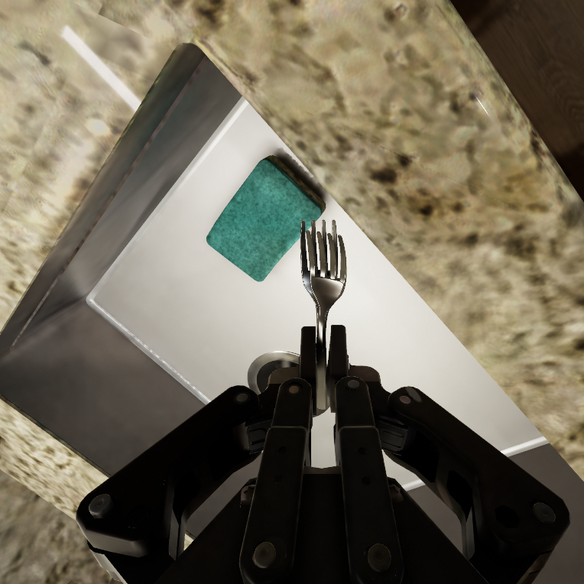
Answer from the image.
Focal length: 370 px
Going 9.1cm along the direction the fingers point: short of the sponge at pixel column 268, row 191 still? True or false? true
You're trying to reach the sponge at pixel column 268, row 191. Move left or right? left
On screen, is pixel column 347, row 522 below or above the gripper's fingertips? below
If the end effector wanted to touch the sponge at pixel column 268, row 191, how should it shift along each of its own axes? 4.8cm to the left, then 2.2cm up, then 19.0cm forward
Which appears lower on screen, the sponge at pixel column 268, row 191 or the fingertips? the fingertips
